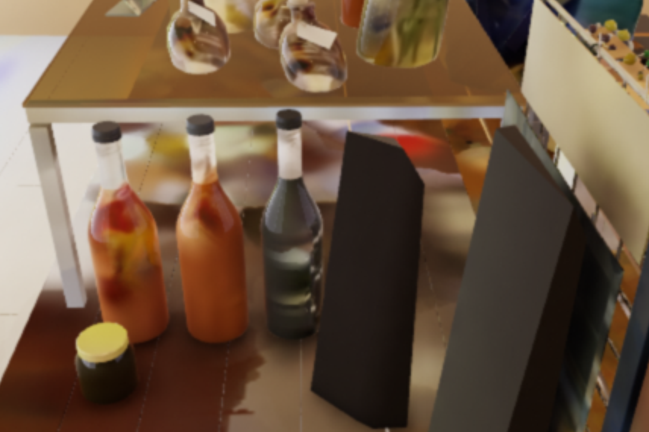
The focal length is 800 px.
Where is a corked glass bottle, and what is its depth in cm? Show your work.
Location: (310, 56)
Opposite edges: (279, 48), (331, 30)
Apparent size = sqrt((331 - 279)**2 + (48 - 30)**2) = 55 px
True size ~ 6.9 cm
Distance = focal length * true size / apparent size = 800 * 6.9 / 55 = 100.4 cm
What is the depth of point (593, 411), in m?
0.969
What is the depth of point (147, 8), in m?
1.256
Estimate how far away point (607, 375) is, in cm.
102.5
